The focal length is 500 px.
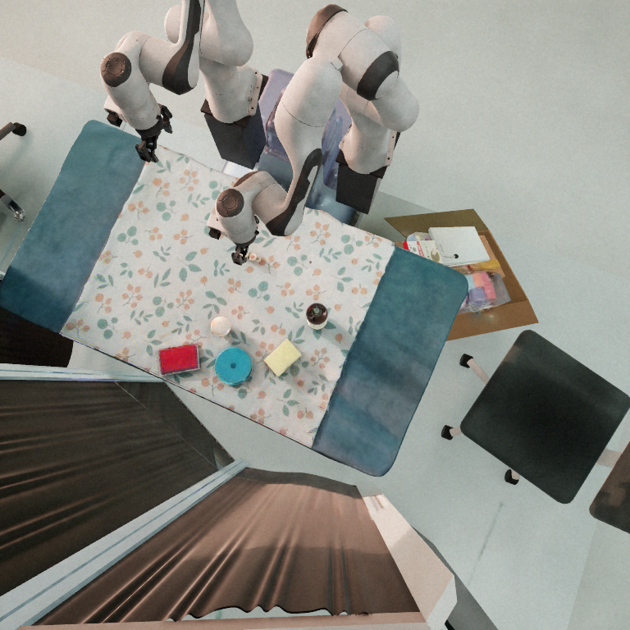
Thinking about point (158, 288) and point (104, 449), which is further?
point (158, 288)

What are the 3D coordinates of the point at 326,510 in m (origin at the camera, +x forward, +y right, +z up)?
(1.220, 0.027, -0.474)

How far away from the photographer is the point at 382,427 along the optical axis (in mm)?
1568

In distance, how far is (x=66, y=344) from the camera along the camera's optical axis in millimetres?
2161

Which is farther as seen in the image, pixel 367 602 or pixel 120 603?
pixel 120 603

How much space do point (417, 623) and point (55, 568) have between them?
47.9cm

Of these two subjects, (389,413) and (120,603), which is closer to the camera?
(120,603)

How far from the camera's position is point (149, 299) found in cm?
163.8

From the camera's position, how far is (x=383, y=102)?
50.50 inches

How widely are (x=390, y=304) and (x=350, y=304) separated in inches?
5.01

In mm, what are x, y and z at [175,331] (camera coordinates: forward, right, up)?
(1620, -447, -54)

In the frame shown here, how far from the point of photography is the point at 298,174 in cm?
114.8

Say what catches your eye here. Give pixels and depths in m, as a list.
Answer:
- yellow sponge (289, 357): 1.575 m
- dark brown bottle (312, 321): 1.467 m
- office chair (558, 396): 1.826 m
- blue round disc (238, 367): 1.585 m
- red flat box (171, 360): 1.591 m

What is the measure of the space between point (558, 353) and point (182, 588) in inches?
63.77

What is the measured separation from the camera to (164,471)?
1363 mm

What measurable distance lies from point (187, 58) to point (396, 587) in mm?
1098

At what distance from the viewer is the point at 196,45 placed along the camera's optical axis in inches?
44.57

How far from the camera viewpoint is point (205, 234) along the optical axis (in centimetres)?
167.2
